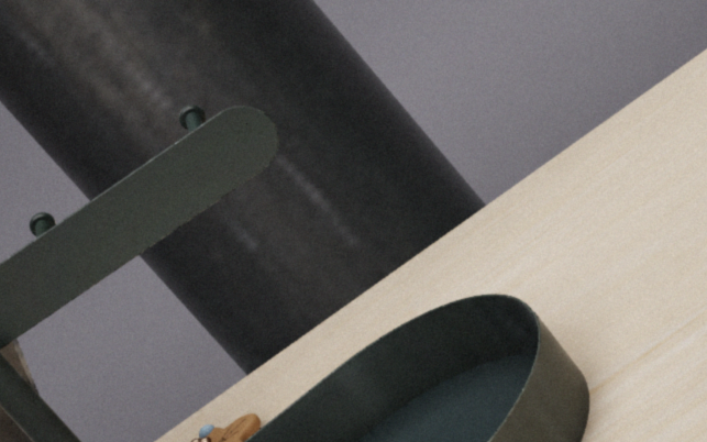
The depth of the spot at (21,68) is 6.0 feet.
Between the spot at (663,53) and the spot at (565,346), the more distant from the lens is the spot at (663,53).
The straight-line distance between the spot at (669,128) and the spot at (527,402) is 0.7 feet.
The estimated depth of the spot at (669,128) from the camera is 4.8 feet.
